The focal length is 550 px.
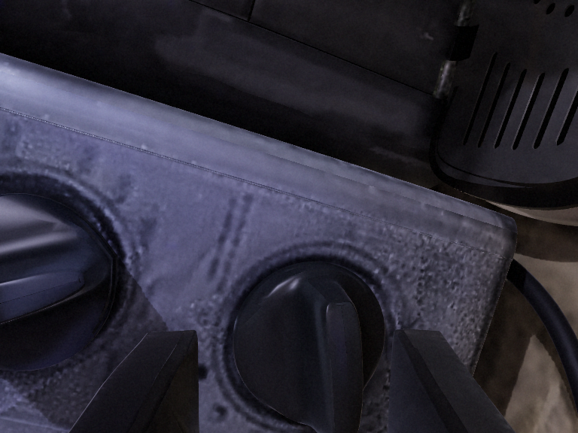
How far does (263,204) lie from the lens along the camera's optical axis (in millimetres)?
113

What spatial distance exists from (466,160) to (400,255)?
0.229ft

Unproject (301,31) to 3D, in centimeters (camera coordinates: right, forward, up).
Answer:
(0.4, 18.2, 6.2)

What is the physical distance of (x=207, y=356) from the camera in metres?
0.115

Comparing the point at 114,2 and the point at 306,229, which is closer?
the point at 306,229

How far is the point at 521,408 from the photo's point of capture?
0.160 meters

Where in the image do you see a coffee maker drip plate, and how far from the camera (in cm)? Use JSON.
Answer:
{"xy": [552, 48], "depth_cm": 15.6}

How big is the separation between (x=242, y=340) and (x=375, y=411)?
0.038 m

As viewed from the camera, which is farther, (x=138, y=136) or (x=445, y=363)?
(x=138, y=136)

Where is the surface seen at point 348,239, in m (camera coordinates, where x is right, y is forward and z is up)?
(0.013, 0.118, -0.005)

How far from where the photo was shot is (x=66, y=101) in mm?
105

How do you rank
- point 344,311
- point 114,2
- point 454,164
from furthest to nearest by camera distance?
point 454,164 → point 114,2 → point 344,311

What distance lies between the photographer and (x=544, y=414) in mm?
153

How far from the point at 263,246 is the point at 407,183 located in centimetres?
3.6

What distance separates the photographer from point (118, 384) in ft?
0.204

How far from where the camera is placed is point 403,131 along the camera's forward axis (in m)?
0.201

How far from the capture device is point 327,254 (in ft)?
0.386

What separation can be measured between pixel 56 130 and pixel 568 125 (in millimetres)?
143
